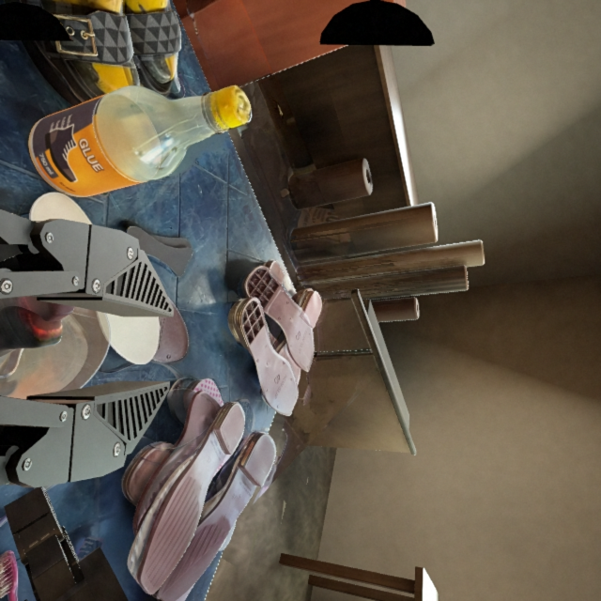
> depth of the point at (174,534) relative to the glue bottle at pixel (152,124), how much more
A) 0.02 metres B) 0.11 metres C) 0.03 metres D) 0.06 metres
B
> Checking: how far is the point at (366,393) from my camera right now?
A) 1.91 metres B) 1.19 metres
A
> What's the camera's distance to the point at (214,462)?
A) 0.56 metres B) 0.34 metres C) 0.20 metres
A
